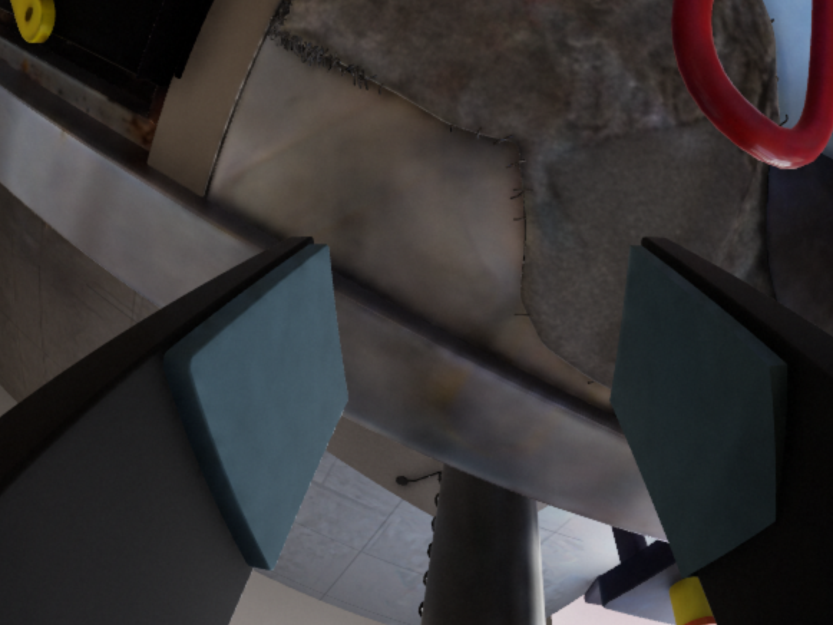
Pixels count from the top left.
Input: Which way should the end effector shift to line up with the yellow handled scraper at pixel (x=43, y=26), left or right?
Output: left
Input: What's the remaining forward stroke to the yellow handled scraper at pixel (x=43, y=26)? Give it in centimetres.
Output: around 13.4 cm
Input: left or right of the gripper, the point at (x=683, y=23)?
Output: right
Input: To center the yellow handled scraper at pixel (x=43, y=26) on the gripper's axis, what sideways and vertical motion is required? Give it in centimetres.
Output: left 28.3 cm, up 13.9 cm
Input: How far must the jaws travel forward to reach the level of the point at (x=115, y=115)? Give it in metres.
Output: around 0.170 m
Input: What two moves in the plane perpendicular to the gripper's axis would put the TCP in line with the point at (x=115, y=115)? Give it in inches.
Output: left 9.5 in, up 2.6 in
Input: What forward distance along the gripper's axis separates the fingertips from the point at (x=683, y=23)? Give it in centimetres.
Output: around 0.5 cm
